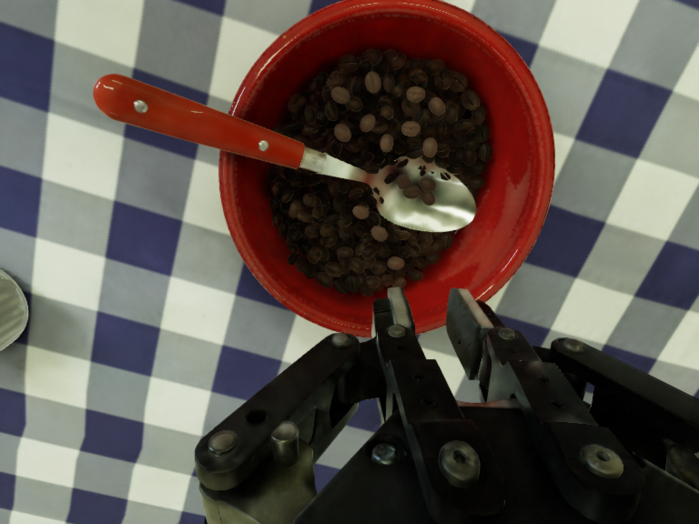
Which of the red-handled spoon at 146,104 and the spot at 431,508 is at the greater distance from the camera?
The red-handled spoon at 146,104, I'd say.
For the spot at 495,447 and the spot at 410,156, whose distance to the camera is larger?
It would be the spot at 410,156.
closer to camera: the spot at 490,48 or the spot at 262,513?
That would be the spot at 262,513.
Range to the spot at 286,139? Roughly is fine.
I'd estimate 18 centimeters.
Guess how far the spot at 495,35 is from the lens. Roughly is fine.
17 centimeters or so.
